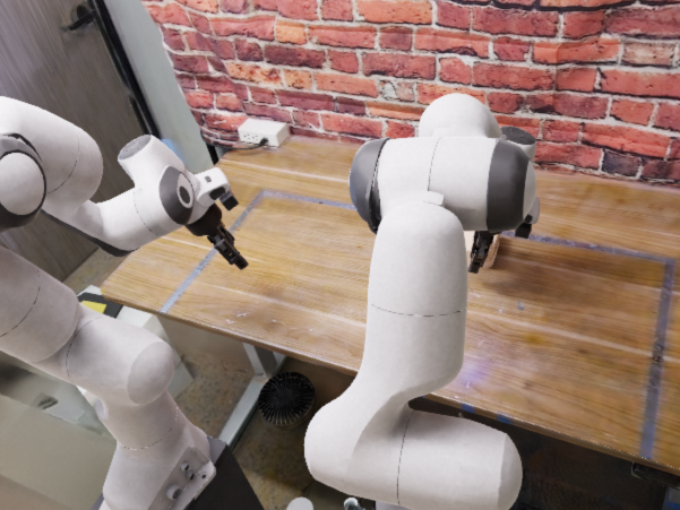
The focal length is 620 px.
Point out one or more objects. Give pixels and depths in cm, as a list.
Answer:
- black ribbed cylinder (283, 406): 214.9 cm
- white power strip (258, 130): 188.1 cm

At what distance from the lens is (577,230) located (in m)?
1.435

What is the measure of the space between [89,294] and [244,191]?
98.7cm

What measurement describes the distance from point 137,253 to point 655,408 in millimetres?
1247

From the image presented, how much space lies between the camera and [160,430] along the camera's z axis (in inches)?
40.14

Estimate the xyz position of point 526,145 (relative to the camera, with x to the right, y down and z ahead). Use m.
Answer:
(0.325, -0.191, 1.075)

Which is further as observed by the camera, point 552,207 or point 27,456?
point 27,456

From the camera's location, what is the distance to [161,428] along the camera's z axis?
1020mm

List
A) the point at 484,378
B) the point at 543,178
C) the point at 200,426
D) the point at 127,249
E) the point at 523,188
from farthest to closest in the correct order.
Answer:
the point at 200,426 > the point at 543,178 > the point at 484,378 > the point at 127,249 > the point at 523,188

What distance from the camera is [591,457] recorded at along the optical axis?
6.327ft

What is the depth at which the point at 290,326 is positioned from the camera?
1365 mm

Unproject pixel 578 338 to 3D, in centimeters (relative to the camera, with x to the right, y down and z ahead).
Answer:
(47.3, 16.6, 122.1)

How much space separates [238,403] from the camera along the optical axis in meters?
2.288

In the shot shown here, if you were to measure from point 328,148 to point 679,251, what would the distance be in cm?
97.0

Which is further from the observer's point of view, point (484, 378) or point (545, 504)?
point (545, 504)

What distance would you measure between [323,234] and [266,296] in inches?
9.15

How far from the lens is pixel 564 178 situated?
61.97 inches

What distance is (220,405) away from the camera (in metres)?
2.294
